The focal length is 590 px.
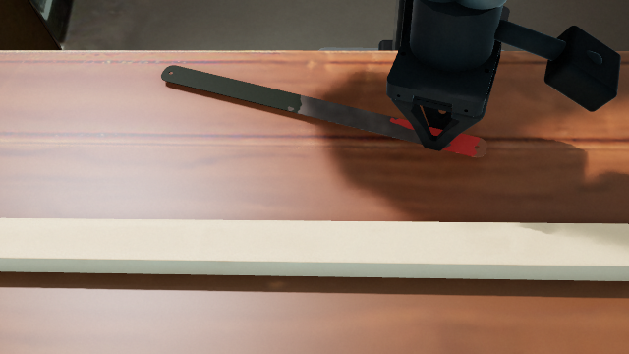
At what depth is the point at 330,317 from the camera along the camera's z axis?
410 mm

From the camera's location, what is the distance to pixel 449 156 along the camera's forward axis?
0.485 meters

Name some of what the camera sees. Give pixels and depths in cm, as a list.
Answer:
- long cream strip (31, 242): 43.1 cm

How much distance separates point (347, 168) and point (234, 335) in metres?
0.162

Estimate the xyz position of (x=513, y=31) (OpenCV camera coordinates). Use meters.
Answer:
(0.128, -0.093, 0.380)

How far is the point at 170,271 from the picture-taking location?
0.432 m

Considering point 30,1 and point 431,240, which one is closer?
point 431,240

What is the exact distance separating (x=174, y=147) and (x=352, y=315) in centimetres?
21.2

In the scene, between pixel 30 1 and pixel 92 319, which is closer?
pixel 92 319

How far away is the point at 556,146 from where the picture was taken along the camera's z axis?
48.6 cm

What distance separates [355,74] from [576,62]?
219 mm

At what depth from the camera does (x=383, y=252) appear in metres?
0.412

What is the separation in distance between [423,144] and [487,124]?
0.216 feet

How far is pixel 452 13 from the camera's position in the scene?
360 mm

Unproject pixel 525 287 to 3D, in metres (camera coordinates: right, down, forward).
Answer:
(0.148, 0.078, 0.415)

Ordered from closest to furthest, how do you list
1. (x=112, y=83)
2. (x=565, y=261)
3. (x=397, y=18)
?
(x=565, y=261), (x=112, y=83), (x=397, y=18)

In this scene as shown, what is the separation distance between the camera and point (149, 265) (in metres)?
0.424

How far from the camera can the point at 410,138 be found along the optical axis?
490 millimetres
